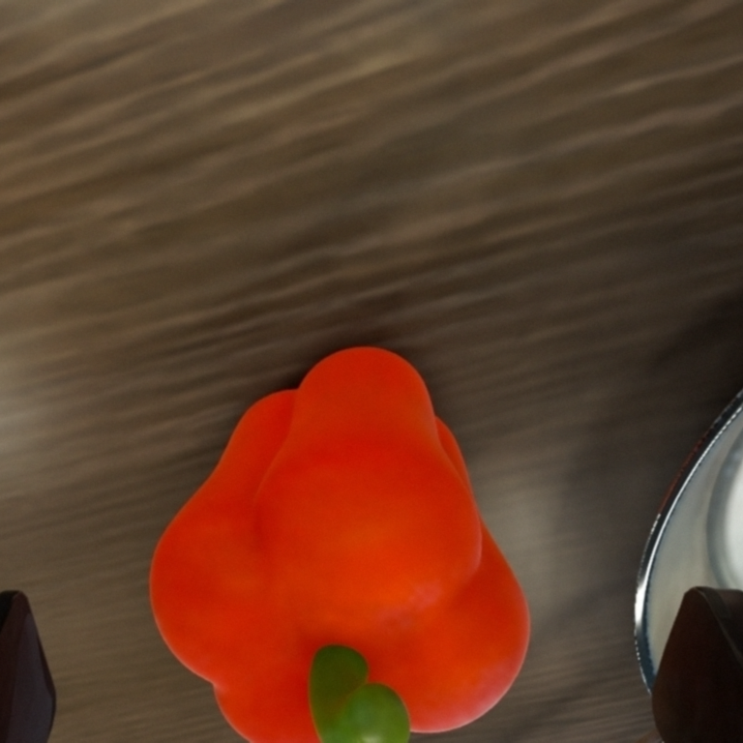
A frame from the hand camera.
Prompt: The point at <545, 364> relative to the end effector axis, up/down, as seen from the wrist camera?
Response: up by 0.9 cm

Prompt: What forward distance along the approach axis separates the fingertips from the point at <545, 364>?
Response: 4.8 cm

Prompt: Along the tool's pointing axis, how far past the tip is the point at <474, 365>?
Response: 4.8 cm

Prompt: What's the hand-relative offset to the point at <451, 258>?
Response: right by 1.8 cm / up by 3.0 cm / forward by 4.9 cm

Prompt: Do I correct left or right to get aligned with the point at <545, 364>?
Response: right

